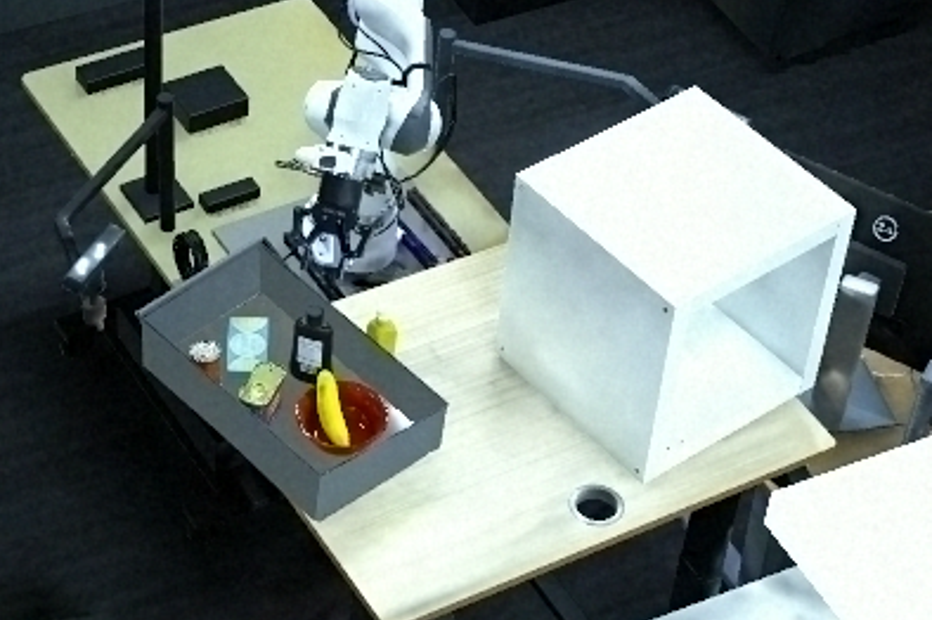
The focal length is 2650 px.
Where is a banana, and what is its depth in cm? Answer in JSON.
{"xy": [334, 429], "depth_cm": 449.6}
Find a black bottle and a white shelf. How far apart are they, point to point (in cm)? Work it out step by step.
Black bottle: pixel (313, 344), depth ≈ 455.6 cm
White shelf: pixel (701, 315), depth ≈ 473.6 cm
Gap across the image ≈ 69.3 cm
Depth gap = 473.6 - 455.6 = 18.0 cm
Distance = √(gap across the image² + depth gap²) = √(69.3² + 18.0²) = 71.6 cm
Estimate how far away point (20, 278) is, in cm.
626.5
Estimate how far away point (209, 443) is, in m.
5.671
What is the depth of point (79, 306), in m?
6.207
